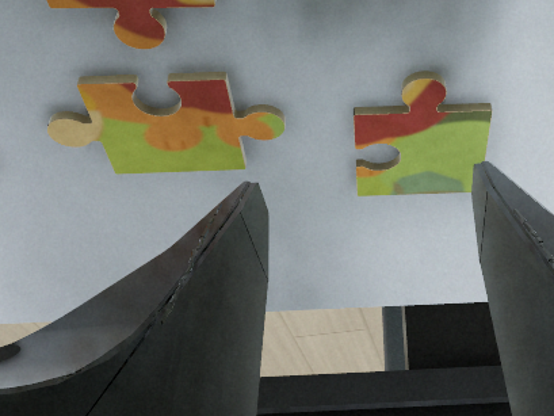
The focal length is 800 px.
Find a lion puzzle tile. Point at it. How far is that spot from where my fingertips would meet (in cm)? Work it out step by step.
Where the fingertips would meet: pixel (362, 164), depth ≈ 14.5 cm
Lion puzzle tile: pixel (203, 109), depth ≈ 16.7 cm
Ahead = object depth − fingertip depth = 16.7 − 14.5 = 2.2 cm
Right of the fingertips ≈ -3.4 cm
Down from the fingertips ≈ -1.1 cm
Straight-line distance = √(ahead² + right² + down²) = √(2.2² + (-3.4)² + (-1.1)²) = 4.2 cm
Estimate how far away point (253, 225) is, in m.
0.139
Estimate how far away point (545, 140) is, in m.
0.184
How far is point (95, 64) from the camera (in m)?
0.160
